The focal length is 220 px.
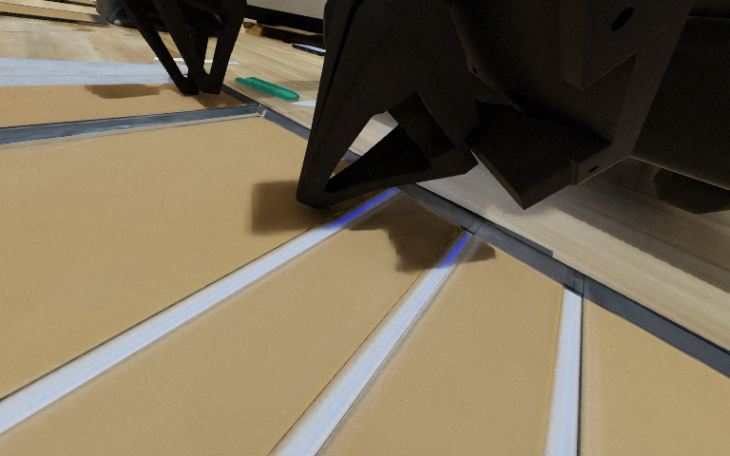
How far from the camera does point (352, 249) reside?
0.332 ft

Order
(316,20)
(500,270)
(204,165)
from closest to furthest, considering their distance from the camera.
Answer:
1. (500,270)
2. (204,165)
3. (316,20)

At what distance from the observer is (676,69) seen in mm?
116

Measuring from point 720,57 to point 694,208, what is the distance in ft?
0.348

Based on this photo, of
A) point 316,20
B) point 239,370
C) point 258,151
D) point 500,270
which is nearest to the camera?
point 239,370

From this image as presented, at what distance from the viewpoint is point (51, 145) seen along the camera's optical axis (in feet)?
0.407

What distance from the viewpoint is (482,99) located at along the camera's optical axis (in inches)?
7.51

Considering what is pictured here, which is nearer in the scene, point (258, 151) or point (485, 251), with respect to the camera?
point (485, 251)

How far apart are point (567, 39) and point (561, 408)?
9.5cm

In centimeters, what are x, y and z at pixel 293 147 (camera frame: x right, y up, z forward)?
(-5.5, 6.1, 16.9)

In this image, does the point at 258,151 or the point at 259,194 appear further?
the point at 258,151

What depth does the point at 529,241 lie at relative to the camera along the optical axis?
139mm

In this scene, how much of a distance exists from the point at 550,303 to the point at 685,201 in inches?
6.62

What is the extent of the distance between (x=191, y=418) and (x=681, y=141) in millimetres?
248

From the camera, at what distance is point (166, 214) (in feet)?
0.327

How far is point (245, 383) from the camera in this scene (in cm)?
6.0

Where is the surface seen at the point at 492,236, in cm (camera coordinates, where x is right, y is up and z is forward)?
(7.2, -0.5, 12.5)

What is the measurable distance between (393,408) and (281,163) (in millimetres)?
142

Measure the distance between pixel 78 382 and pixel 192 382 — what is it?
0.087 ft

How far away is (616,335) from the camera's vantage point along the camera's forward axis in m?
0.089

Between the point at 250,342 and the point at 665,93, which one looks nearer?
the point at 250,342

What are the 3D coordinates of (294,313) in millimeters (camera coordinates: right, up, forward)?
(-24, -29, 76)

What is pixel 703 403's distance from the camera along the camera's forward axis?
75 millimetres
